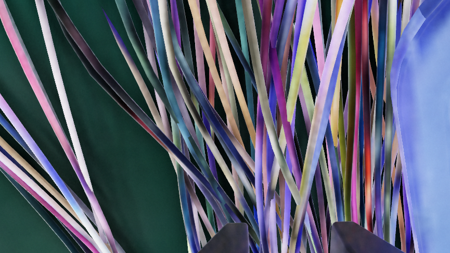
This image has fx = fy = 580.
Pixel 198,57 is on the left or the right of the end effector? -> left
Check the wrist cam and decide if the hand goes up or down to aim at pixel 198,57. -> up
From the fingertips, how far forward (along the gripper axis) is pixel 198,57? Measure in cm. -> 0.9 centimeters
